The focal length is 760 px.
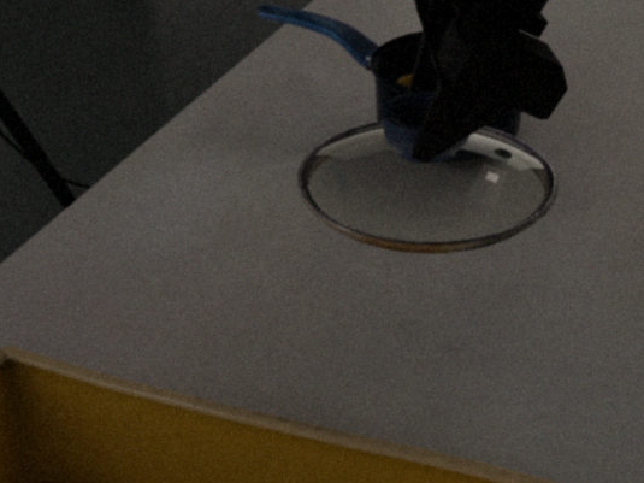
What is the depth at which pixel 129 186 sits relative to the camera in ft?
2.619

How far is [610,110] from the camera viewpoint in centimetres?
89.7

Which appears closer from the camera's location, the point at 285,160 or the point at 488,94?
the point at 488,94

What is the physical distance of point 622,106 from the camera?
0.903 meters

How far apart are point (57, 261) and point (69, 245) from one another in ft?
0.085

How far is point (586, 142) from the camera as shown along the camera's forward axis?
0.837 m

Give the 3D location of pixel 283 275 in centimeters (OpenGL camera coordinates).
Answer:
(-3.4, -3.0, -67.0)

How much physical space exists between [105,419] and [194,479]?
69 millimetres

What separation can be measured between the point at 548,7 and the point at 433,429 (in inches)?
33.75

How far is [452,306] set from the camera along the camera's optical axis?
62.9cm

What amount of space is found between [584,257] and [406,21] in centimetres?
59.9

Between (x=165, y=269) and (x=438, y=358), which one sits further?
(x=165, y=269)

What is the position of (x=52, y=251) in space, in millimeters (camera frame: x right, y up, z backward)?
(-252, -9, -710)

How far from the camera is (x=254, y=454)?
1.482 ft

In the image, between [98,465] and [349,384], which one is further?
[349,384]

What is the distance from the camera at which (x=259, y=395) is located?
55.8cm

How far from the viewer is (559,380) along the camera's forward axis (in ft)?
1.839
